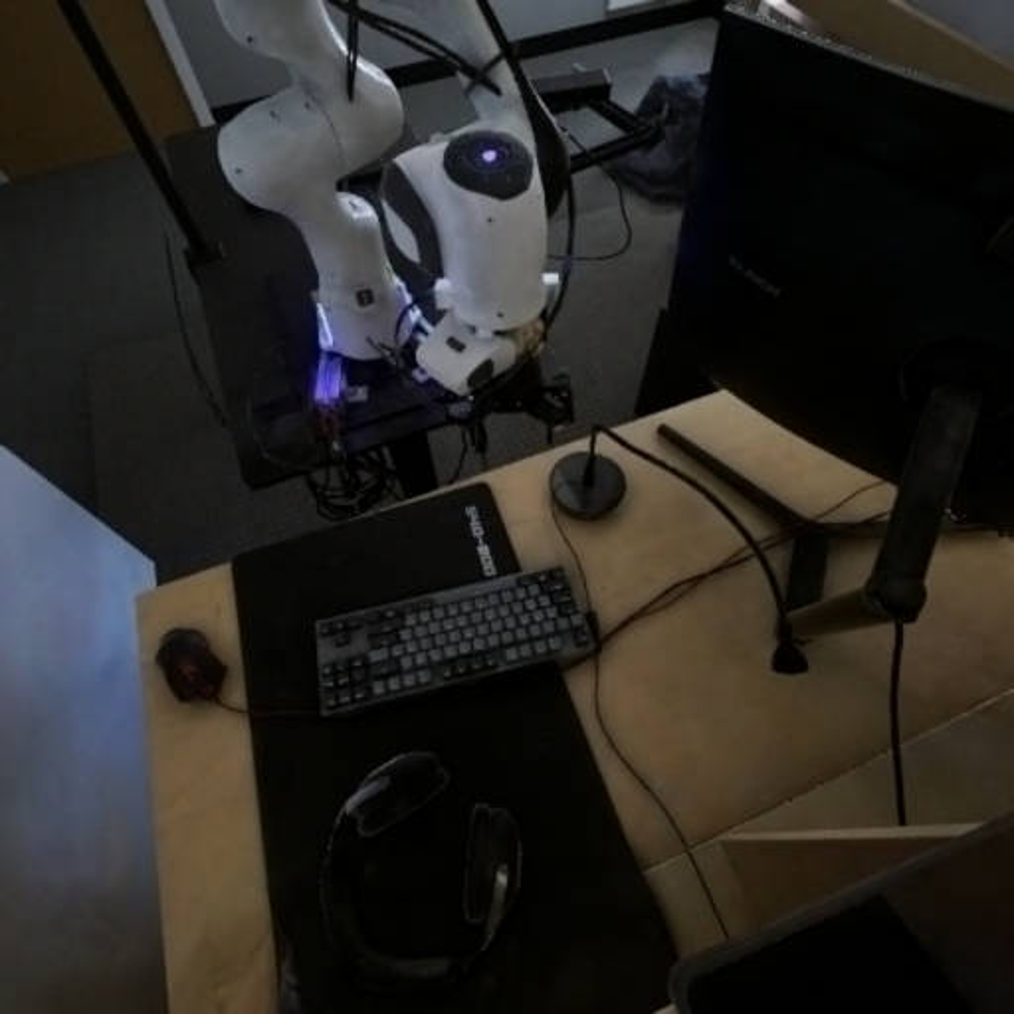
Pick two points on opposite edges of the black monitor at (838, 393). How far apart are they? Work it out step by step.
Real span: about 54.6 cm
Edge pixels: (838, 46), (838, 633)
Span in pixels = 633 - 46 = 587 px
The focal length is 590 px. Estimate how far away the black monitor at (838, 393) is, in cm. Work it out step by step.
Distance from the camera = focal length * real span / span in pixels = 590 * 54.6 / 587 = 54.9 cm
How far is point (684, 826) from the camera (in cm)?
68.8
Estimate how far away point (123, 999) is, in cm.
101.5
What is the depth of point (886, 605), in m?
0.537
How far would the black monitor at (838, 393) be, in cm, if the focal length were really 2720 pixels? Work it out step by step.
Distance from the camera = focal length * real span / span in pixels = 2720 * 54.6 / 587 = 253.0 cm
